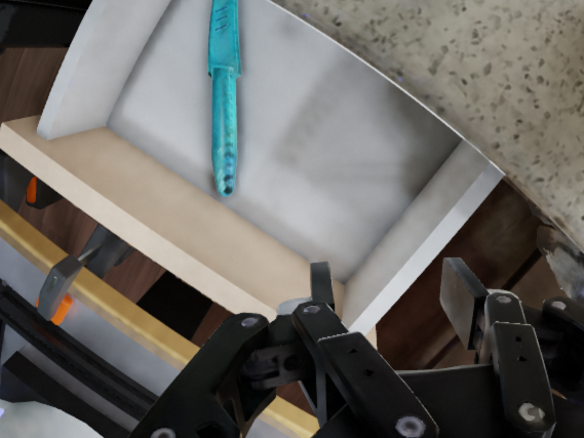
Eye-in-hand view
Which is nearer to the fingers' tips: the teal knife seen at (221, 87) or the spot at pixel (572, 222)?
The spot at pixel (572, 222).

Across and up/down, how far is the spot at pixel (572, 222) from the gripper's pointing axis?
Right: 9.8 cm, up: 2.1 cm.

